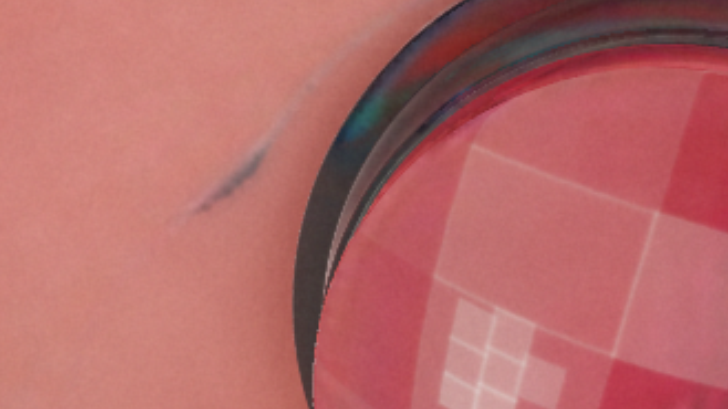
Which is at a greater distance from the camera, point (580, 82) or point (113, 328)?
Point (113, 328).
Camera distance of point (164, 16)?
19.4 cm.
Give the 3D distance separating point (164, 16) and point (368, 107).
2.8 cm.
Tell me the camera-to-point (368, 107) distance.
18.2 cm.
